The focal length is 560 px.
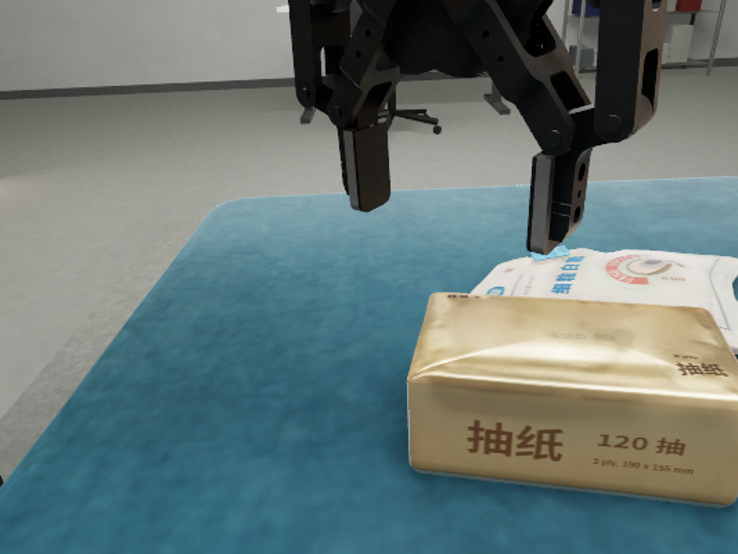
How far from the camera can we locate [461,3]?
17.5 centimetres

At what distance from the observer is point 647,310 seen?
1.005 feet

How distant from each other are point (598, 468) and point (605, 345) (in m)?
0.06

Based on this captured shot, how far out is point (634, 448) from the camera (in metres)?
0.27

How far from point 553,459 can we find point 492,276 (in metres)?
0.22

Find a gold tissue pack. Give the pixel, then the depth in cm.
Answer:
(472, 412), 27.6 cm

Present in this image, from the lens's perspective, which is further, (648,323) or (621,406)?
(648,323)

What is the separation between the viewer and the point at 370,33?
207mm

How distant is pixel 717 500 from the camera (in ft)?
0.88

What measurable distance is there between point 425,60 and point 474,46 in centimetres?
2.5

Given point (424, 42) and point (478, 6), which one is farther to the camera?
point (424, 42)

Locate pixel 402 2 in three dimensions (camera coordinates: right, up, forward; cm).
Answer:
(1.1, 9.4, 19.2)

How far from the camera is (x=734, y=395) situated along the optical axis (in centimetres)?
24.6

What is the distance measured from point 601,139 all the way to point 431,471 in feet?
0.66

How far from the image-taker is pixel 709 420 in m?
0.25

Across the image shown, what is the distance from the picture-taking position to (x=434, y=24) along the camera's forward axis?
0.19m

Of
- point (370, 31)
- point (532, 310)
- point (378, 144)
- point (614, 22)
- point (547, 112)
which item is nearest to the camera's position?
point (614, 22)

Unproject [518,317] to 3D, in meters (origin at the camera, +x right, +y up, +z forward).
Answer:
(0.082, -0.022, 0.306)
